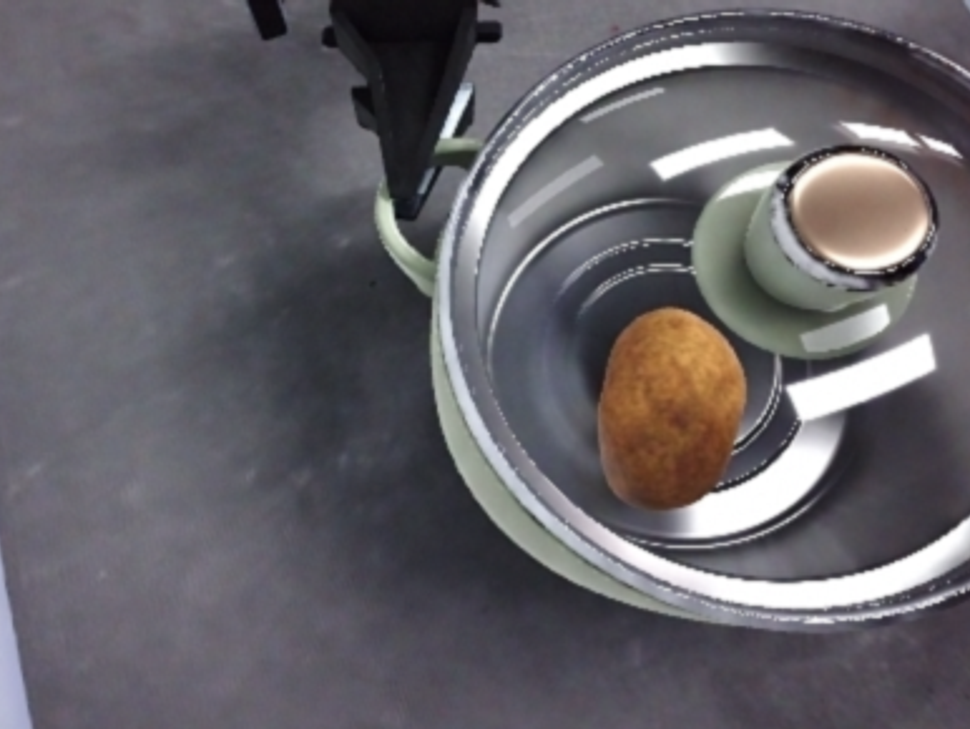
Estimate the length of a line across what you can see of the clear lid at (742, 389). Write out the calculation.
True size ≈ 23.1 cm
Edge pixels: (742, 10), (742, 625)
Size in the image = 625 - 10 = 615 px
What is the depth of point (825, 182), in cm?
17.4
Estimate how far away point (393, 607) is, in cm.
37.7
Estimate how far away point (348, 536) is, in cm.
38.8
